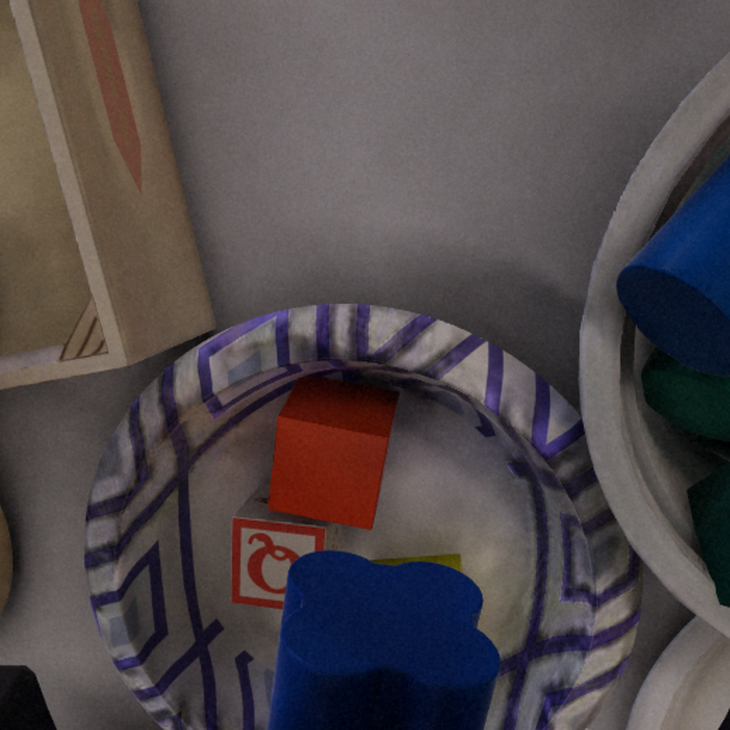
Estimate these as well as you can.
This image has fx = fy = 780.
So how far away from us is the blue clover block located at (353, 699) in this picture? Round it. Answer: Around 5 inches
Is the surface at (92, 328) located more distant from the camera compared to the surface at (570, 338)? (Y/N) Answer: N
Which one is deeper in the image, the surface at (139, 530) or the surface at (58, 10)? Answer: The surface at (139, 530)
